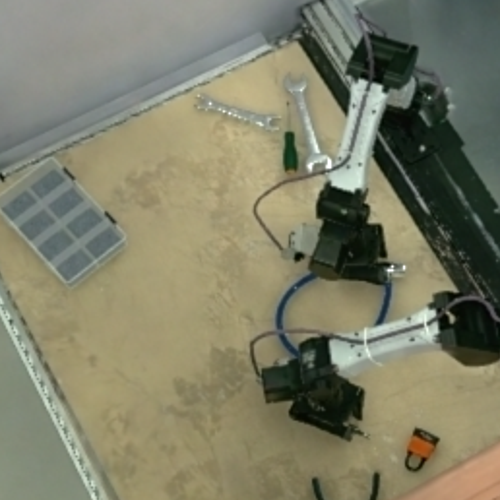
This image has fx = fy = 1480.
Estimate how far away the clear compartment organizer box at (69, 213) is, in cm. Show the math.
Physical size ≈ 13.9 cm
Edges: (32, 247), (89, 196)
Apparent size = √((89 - 32)² + (247 - 196)²) = 76 px
Distance = focal length · physical size / apparent size = 1480 · 13.9 / 76 = 270.7 cm
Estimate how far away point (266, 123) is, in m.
2.76
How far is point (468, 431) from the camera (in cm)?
253.5
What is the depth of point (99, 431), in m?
2.54
